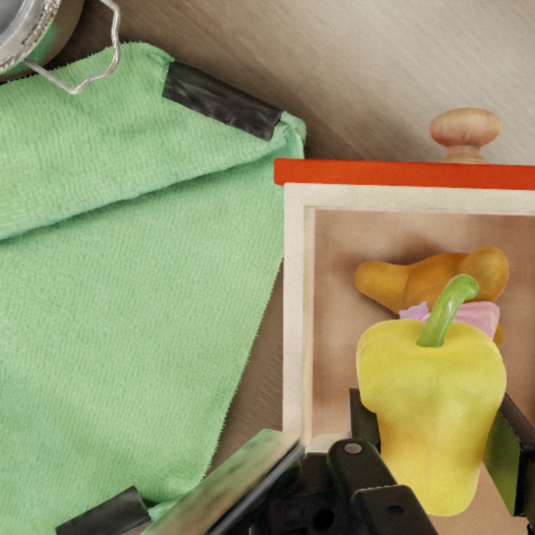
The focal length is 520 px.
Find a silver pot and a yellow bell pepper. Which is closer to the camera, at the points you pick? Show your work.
Silver pot: pixel (50, 31), depth ≈ 19.1 cm
Yellow bell pepper: pixel (440, 363), depth ≈ 14.4 cm
Compare the depths: 14.4 < 19.1
Closer to the camera: yellow bell pepper
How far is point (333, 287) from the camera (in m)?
0.223
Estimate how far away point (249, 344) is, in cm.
23.8
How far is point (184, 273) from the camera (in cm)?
23.0
